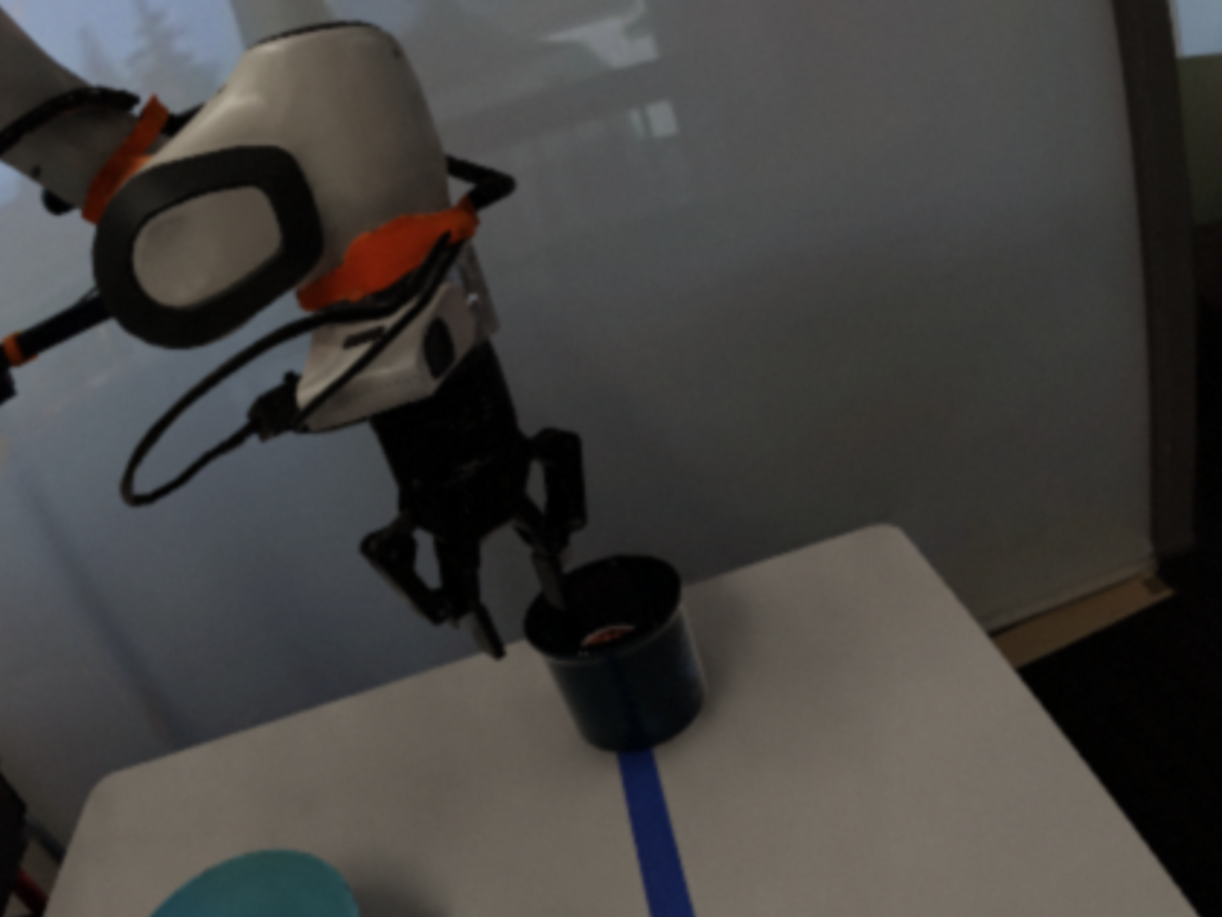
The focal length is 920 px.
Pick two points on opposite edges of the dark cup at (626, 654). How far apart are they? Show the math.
True size ≈ 13.0 cm
Edges: (582, 565), (669, 739)
Size in the image = √((669 - 582)² + (739 - 565)²) = 195 px
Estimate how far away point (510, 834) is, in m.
0.546
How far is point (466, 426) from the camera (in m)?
0.437
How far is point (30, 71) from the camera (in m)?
0.329
